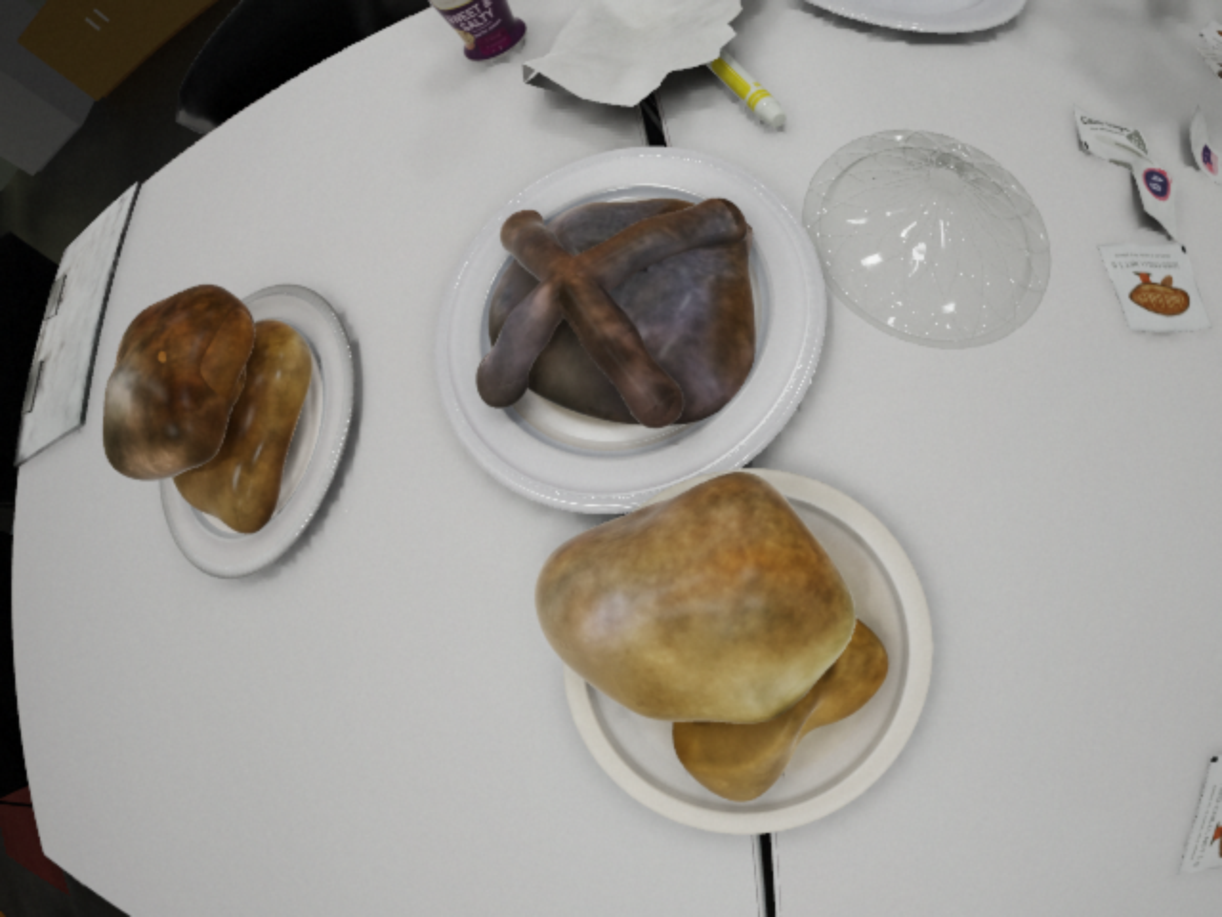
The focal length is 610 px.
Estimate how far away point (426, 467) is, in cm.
29.2
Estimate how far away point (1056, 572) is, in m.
0.202
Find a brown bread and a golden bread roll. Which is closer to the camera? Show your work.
Brown bread: pixel (680, 277), depth: about 24.1 cm
Golden bread roll: pixel (690, 631), depth: about 17.0 cm
Comparison: 17.0 < 24.1
Closer to the camera: golden bread roll
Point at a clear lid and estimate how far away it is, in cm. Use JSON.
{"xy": [982, 274], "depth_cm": 21.7}
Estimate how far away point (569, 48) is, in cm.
30.1
